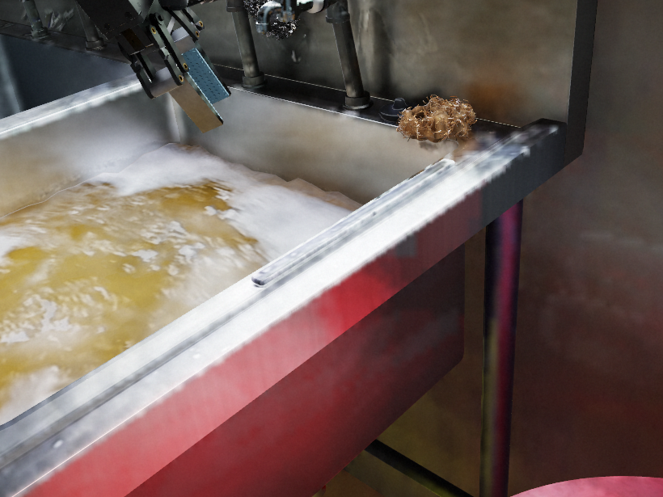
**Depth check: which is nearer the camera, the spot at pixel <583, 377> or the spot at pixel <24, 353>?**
spot at pixel <24, 353>

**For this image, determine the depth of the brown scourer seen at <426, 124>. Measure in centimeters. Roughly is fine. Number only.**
74

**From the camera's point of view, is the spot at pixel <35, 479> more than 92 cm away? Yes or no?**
no

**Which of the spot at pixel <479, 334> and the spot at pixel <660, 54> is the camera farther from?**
spot at pixel <479, 334>

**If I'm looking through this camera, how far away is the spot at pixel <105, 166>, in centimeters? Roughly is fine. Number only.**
103

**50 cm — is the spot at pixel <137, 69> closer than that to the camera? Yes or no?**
no

